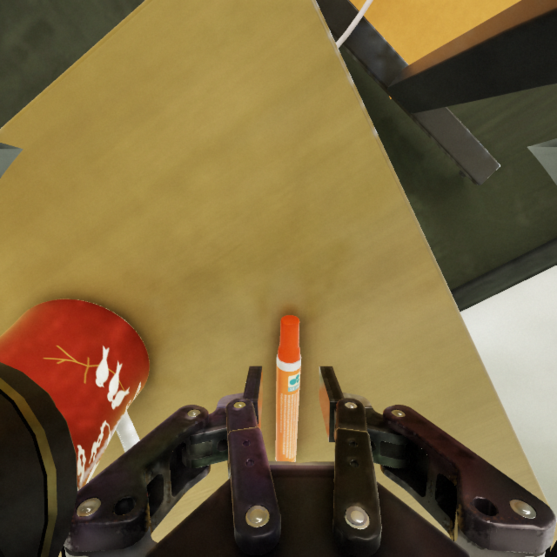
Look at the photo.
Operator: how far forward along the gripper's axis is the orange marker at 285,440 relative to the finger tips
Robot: 4.0 centimetres
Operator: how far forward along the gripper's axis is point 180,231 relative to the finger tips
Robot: 2.0 centimetres
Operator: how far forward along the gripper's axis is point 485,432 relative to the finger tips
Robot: 6.0 centimetres
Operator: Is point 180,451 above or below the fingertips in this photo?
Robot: below
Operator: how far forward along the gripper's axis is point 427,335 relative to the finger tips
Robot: 3.8 centimetres
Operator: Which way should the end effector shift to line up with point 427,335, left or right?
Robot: right
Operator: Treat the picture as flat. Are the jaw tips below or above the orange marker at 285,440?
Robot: above
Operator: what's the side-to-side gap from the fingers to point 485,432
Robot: 15.9 centimetres right
